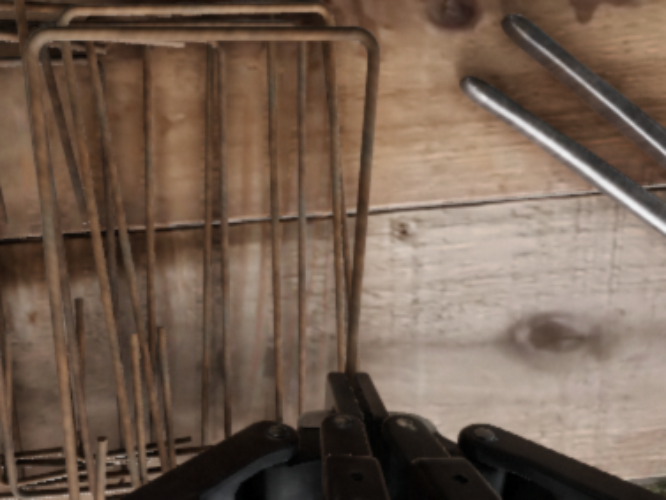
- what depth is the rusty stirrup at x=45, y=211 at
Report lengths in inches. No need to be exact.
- In this image, the depth of the rusty stirrup at x=45, y=211 is roughly 5 in.
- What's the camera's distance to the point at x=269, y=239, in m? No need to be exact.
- The point at x=269, y=239 has a depth from the camera of 0.22 m.
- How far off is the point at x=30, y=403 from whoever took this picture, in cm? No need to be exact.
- From the lens, the point at x=30, y=403 is about 21 cm away.
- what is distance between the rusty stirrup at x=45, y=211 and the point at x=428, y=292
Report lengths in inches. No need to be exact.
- The rusty stirrup at x=45, y=211 and the point at x=428, y=292 sit about 7 in from each other.
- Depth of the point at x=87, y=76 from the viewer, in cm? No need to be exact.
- Along the camera's viewing axis, the point at x=87, y=76 is 20 cm out.
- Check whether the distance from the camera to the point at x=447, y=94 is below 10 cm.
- no
